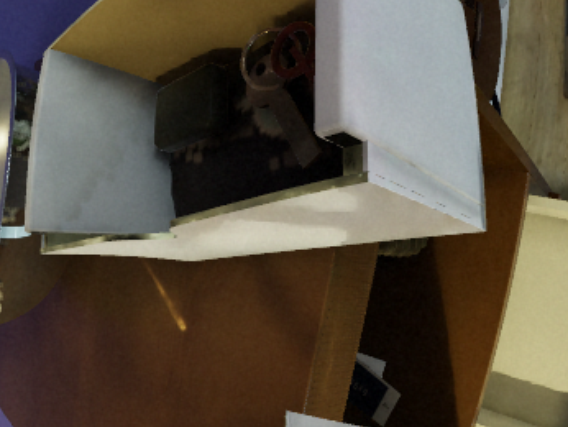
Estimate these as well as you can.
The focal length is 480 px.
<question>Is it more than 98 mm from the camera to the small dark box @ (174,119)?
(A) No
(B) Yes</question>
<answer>B</answer>
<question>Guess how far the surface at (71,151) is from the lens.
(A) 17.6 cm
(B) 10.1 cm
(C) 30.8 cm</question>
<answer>A</answer>
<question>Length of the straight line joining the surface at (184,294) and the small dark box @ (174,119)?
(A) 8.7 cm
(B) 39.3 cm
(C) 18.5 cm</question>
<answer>A</answer>
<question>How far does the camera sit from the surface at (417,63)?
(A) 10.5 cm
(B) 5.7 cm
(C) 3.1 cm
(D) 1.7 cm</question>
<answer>A</answer>
